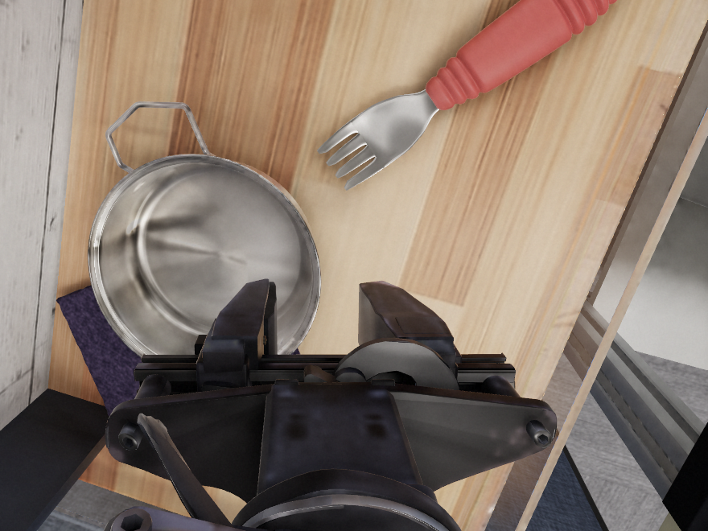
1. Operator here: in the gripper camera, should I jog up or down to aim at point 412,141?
up
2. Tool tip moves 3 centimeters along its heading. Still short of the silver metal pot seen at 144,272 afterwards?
yes
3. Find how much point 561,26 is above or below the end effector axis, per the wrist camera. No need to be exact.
10 centimeters up
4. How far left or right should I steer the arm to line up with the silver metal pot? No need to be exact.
8 centimeters to the left
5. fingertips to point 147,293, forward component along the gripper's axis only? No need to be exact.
7 centimeters
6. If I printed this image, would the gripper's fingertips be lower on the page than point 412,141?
yes
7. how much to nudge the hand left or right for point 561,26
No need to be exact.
9 centimeters to the right
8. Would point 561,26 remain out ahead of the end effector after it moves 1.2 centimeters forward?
yes
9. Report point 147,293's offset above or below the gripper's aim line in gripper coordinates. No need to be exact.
2 centimeters down
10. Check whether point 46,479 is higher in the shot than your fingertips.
no
